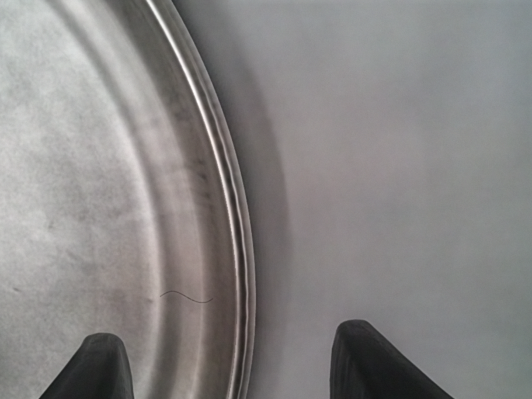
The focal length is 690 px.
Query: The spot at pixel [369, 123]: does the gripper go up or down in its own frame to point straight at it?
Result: up
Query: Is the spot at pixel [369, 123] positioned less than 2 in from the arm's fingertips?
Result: nope
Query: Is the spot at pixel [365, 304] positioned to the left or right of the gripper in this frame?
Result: right
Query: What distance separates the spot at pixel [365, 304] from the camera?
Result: 6.8 in
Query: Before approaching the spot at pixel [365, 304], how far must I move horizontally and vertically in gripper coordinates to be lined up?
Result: 1.4 in right, then 0.6 in down
